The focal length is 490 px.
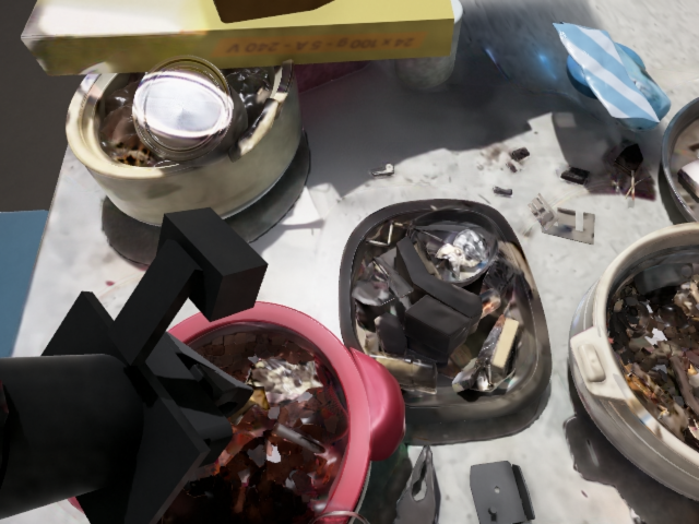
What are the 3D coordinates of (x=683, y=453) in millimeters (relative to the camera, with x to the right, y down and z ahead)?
(196, 113, 288)

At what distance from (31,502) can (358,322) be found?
0.278 metres

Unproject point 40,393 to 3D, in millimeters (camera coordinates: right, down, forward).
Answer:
(-109, 46, 173)

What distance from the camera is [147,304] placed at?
19.3 centimetres

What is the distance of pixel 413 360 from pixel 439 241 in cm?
12.3

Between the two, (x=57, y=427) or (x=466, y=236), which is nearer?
(x=57, y=427)

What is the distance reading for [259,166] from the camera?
468 millimetres

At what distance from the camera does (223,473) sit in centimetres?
32.2

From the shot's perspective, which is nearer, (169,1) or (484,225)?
(484,225)

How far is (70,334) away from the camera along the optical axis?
0.763 feet

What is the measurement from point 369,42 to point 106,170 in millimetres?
269

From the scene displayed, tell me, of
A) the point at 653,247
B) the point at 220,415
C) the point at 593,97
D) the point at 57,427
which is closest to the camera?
the point at 57,427

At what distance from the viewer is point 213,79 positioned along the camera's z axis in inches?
16.09

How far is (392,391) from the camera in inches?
13.18

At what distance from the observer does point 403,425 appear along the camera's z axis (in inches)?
12.81

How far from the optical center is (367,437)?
0.316 meters

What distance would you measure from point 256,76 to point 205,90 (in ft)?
0.327
